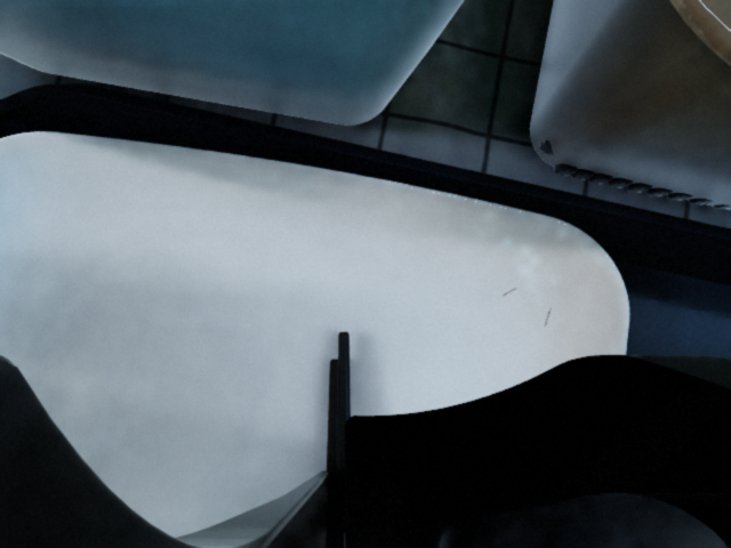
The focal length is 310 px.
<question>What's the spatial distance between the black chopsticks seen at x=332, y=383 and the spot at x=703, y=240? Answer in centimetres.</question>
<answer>Somewhere around 15.4 cm.</answer>
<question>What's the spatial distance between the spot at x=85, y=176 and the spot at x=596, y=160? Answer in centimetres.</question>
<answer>Somewhere around 18.5 cm.</answer>
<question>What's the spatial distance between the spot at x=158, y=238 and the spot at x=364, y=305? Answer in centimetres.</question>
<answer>Somewhere around 8.3 cm.</answer>
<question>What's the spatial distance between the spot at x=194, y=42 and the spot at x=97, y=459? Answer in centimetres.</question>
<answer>Somewhere around 14.3 cm.</answer>
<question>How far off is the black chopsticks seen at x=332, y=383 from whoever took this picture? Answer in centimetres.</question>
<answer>10.8 cm.</answer>
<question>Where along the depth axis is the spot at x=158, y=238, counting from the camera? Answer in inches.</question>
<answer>I'd say 4.6 in.</answer>
